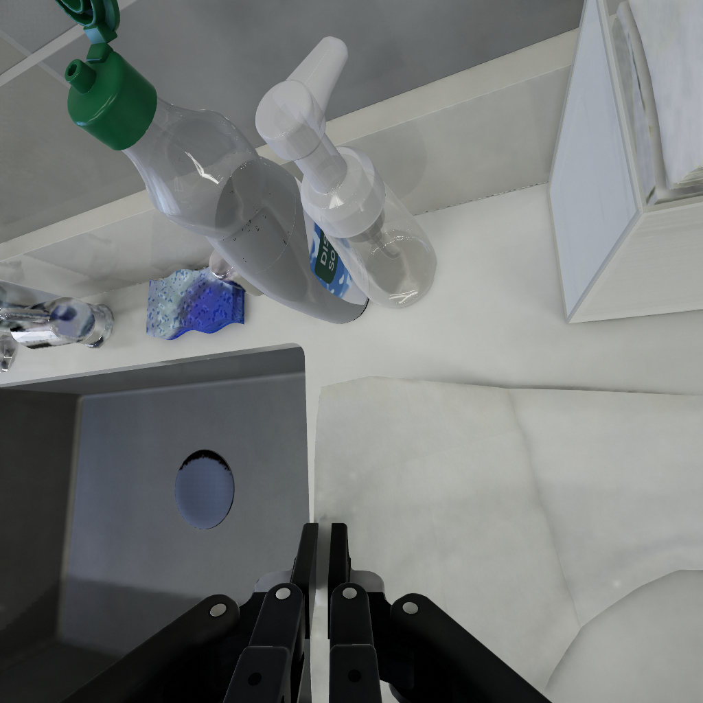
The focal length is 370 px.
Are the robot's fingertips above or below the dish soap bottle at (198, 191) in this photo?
The robot's fingertips appear below the dish soap bottle at (198, 191) in the photo.

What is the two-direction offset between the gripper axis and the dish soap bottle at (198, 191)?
Slide 5.4 centimeters to the left and 15.1 centimeters up.

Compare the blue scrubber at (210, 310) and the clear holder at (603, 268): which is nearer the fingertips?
The clear holder, it's closer.

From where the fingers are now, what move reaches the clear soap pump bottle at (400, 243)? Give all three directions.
It's 4.1 centimeters to the right, 14.1 centimeters up and 8.6 centimeters forward.

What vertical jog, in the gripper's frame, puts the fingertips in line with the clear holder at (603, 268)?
The TCP, moving up or down in the gripper's frame to center on the clear holder at (603, 268), needs to go 11.9 centimeters up.

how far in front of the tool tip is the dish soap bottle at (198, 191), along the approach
Roughly 1.5 centimeters.

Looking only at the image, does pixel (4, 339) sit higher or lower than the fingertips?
Pixel (4, 339) is higher in the image.

